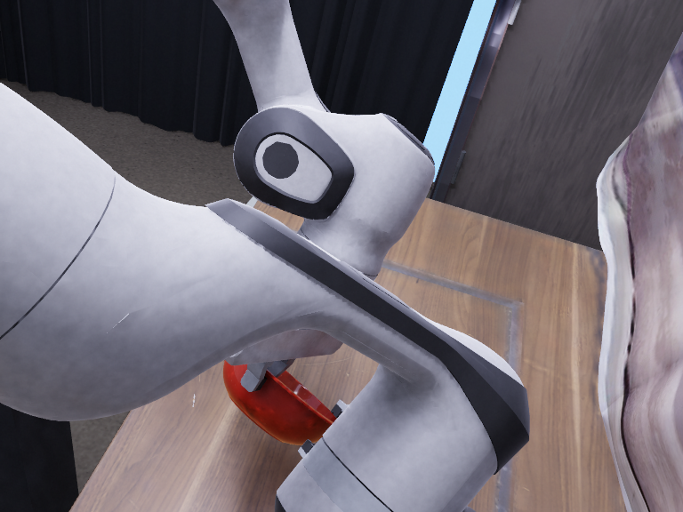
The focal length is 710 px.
From the viewpoint of this photo, point (92, 510) is 76.5 cm away.
The depth of point (682, 418) is 77.3 cm.
From point (396, 262) to point (423, 191) it is 52.2 cm.
The distance from point (512, 258) to point (92, 510) is 78.0 cm.
Of point (512, 258) and point (116, 209), the one with the larger depth is point (512, 258).
distance from point (116, 209) to point (682, 418) is roughly 69.9 cm
Out of point (423, 191) and point (479, 288), the one further from the camera is point (479, 288).
Point (396, 262) has a depth from the camera of 116.2 cm.
